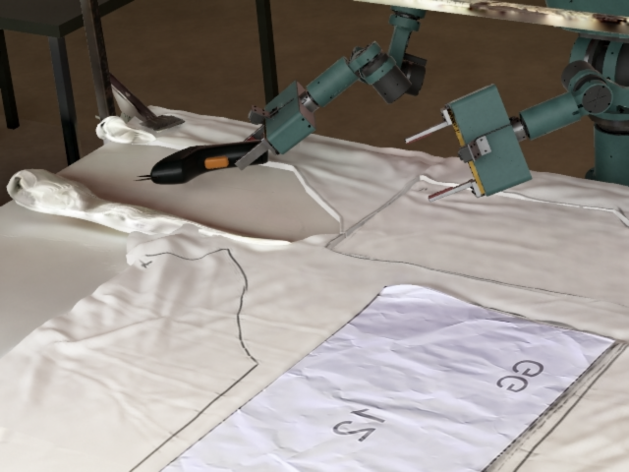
How far is the metal spring clamp @ (129, 109) to the black electric scissors @ (213, 159)?
Answer: approx. 0.40 m
Find the distance between the black electric scissors @ (213, 159) and the camera.
Answer: approx. 2.96 m
What depth does the camera see the metal spring clamp @ (129, 109) at?
Answer: approx. 3.31 m
